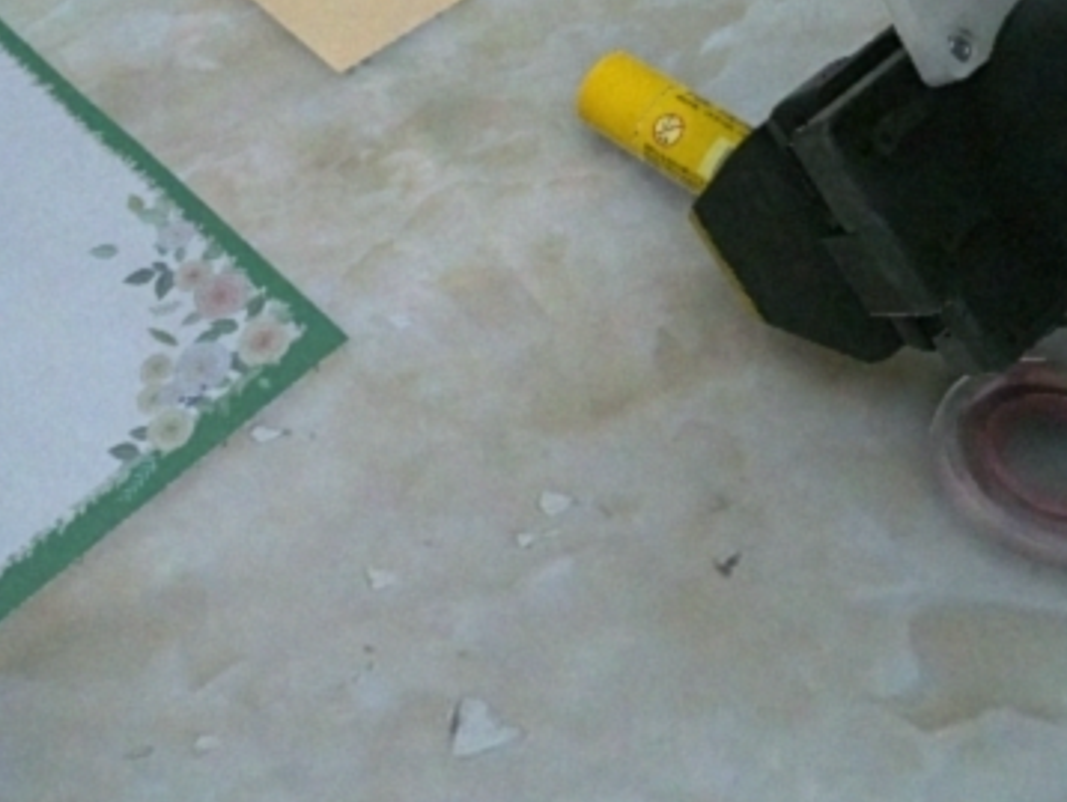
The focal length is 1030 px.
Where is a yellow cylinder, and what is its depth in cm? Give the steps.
Position in the image: (621, 79)
Endpoints: (599, 132), (646, 62)
Size in pixels = sqrt((646 - 599)^2 + (132 - 62)^2) = 84 px
Physical size ≈ 2.5 cm
Depth = focal length * physical size / size in pixels = 1030 * 2.5 / 84 = 30.7 cm
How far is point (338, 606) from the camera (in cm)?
25.6
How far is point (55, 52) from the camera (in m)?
0.41
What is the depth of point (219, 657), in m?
0.25
